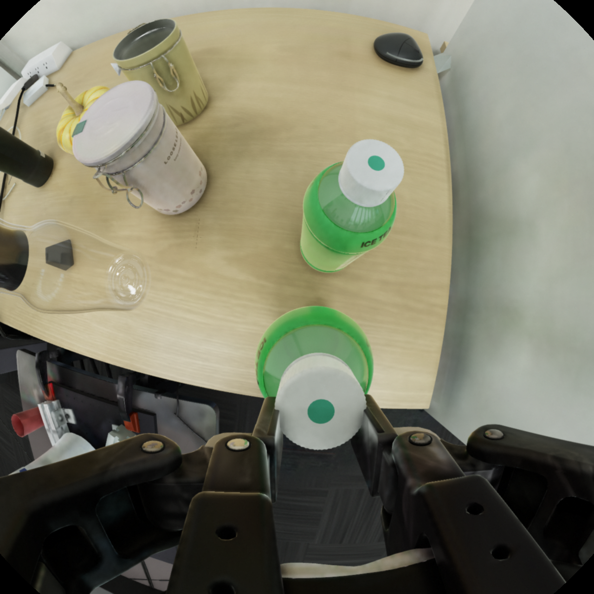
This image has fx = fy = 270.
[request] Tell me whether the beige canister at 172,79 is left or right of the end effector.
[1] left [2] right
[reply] 1
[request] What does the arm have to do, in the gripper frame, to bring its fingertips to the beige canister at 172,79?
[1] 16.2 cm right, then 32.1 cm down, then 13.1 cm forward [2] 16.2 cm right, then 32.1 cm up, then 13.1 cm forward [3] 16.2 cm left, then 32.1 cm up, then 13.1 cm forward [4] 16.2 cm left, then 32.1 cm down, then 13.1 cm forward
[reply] 3
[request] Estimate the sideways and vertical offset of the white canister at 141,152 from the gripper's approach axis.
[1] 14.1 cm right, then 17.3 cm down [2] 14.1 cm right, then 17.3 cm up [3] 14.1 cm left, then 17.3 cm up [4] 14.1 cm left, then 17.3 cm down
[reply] 3
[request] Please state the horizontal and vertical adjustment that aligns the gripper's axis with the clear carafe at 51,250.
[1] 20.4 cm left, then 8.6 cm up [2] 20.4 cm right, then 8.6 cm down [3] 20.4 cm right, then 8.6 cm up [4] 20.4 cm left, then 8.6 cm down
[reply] 1
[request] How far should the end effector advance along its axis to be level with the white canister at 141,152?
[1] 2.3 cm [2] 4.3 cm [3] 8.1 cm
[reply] 3
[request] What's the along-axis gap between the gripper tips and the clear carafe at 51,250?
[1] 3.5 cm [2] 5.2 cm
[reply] 2
